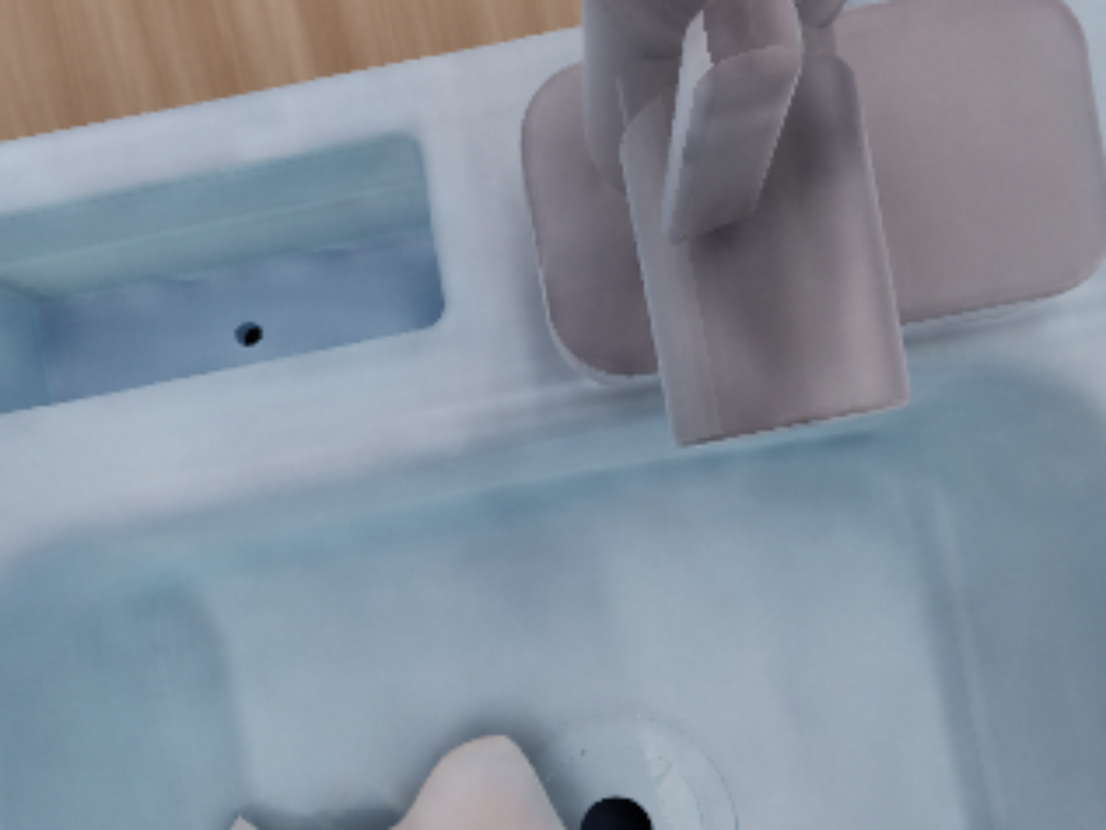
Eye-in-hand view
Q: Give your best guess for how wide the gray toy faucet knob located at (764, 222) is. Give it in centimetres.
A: Best guess: 2.4 cm.
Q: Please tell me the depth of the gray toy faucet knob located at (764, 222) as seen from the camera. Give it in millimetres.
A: Approximately 67 mm.
